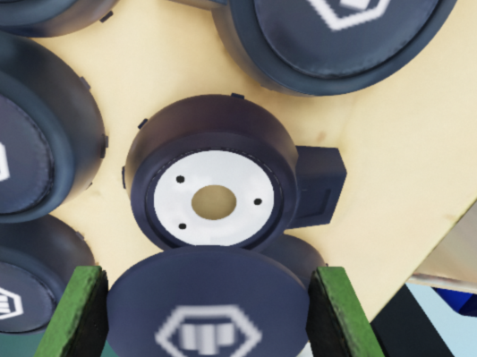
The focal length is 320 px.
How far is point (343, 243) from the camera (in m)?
0.208
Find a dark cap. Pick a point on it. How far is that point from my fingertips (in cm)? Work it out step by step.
Where the fingertips would meet: at (208, 281), depth: about 9.7 cm
Dark cap: at (187, 324), depth: about 9.0 cm
Forward = object depth - fingertip depth = 9.0 - 9.7 = -0.7 cm
Right of the fingertips: about -0.6 cm
Down from the fingertips: about 1.0 cm
Straight-line distance = sqrt(forward^2 + right^2 + down^2) = sqrt((-0.7)^2 + (-0.6)^2 + 1.0^2) = 1.4 cm
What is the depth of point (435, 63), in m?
0.149
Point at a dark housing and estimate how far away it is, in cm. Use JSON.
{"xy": [231, 140], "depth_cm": 13.5}
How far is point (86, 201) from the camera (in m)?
0.186
